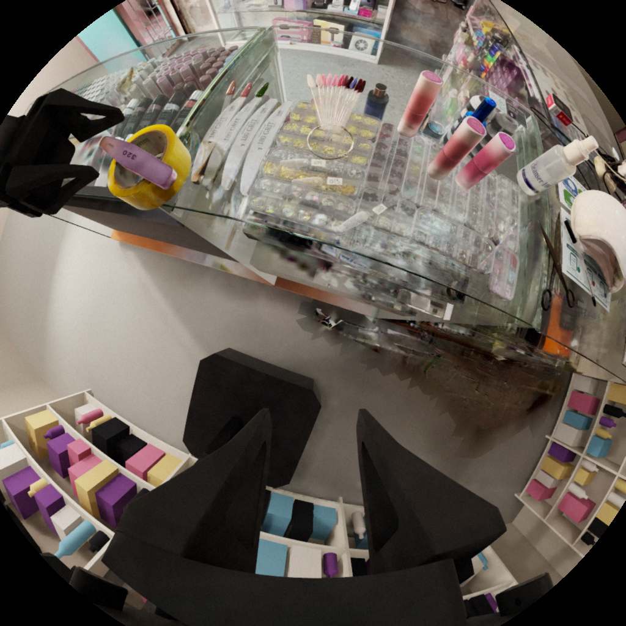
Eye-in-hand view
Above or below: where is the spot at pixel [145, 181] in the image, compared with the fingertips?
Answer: above
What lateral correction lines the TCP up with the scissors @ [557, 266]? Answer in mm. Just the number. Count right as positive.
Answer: 361
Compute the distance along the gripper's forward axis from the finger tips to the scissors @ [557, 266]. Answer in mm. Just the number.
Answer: 174
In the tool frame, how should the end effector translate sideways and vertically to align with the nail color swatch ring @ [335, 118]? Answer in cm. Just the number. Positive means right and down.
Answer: [2.5, -21.4]
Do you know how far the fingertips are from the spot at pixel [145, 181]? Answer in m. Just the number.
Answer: 0.284
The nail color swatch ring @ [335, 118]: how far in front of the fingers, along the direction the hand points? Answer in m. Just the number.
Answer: 0.237
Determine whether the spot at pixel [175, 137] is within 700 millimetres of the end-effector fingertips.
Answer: yep
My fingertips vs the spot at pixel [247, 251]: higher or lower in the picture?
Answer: lower
